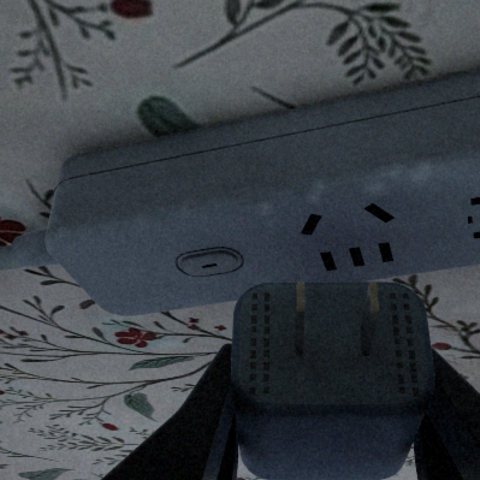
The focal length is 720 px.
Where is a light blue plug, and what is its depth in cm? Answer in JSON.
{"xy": [316, 396], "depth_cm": 13.3}
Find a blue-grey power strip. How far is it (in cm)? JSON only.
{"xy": [225, 193], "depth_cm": 16.8}
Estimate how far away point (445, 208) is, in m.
0.168
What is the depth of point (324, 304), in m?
0.143
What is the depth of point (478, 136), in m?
0.156
